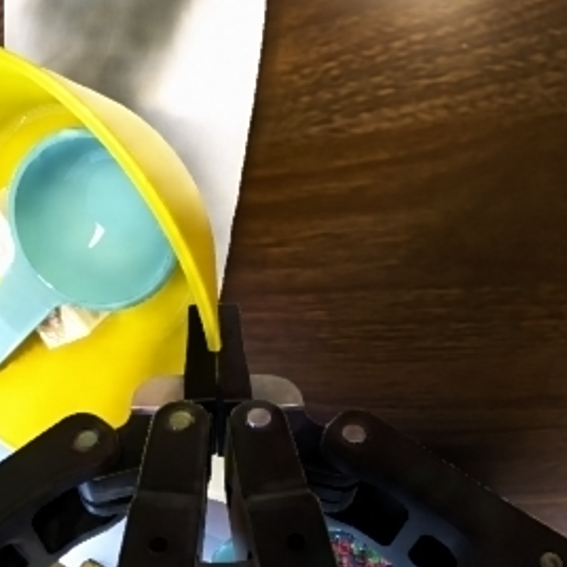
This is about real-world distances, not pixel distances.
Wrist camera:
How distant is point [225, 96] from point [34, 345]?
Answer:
They're about 5.8 inches apart.
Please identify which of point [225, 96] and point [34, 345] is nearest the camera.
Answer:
The nearer one is point [225, 96].
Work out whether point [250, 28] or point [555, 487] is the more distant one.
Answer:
Point [555, 487] is further.
